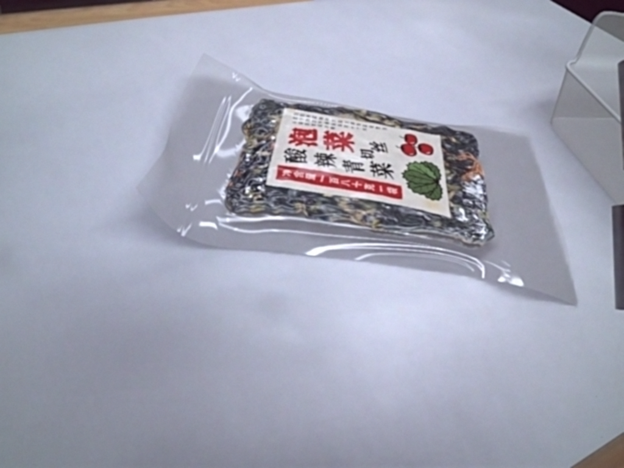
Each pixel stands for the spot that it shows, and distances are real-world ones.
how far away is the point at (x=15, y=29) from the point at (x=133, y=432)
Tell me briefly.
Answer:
approx 44.6 cm
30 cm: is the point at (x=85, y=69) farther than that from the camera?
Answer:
yes
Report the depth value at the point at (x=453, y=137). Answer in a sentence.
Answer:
The camera is 50.6 cm from the point at (x=453, y=137).
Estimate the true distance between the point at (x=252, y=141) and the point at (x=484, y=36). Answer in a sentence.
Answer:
The distance is about 34.9 cm.
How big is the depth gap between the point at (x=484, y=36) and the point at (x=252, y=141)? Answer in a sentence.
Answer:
Depth difference is 23.1 cm.
